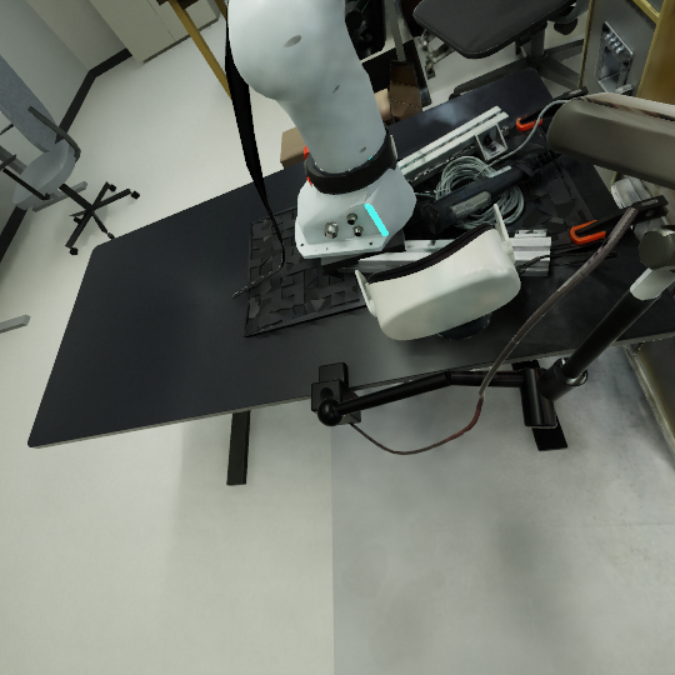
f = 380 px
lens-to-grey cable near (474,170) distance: 679 mm.
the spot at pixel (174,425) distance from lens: 1617 mm.
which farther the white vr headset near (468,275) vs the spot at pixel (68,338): The spot at pixel (68,338).
